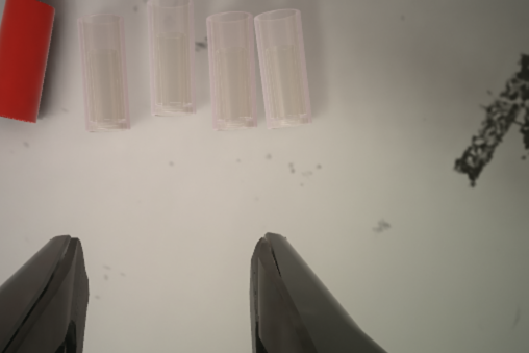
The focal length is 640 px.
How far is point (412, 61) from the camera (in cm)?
21.7
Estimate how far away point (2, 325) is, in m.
0.071
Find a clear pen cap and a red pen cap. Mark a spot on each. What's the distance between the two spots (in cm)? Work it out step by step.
Clear pen cap: at (226, 47), depth ~ 20.2 cm
Red pen cap: at (27, 46), depth ~ 20.1 cm
Gap across the image ~ 6.2 cm
Depth gap = 20.2 - 20.1 = 0.1 cm
Total distance = sqrt(gap across the image**2 + depth gap**2) = sqrt(6.2**2 + 0.1**2) = 6.2 cm
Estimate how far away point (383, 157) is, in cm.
21.9
